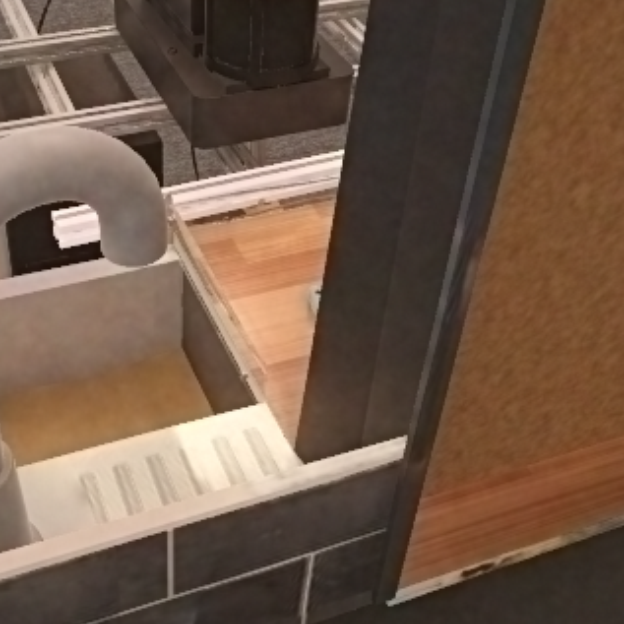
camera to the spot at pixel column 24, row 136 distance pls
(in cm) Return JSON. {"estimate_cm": 31.1}
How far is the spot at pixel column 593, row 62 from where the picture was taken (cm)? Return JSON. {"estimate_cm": 34.7}
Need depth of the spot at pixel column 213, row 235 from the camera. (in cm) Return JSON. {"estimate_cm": 64.0}
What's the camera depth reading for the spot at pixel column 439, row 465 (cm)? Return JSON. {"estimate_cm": 48.4}
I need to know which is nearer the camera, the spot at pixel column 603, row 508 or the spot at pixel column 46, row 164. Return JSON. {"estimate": "spot at pixel column 46, row 164"}
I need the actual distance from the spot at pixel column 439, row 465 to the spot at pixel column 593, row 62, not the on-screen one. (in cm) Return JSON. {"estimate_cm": 21.7}
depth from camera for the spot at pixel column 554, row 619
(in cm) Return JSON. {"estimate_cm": 57.5}
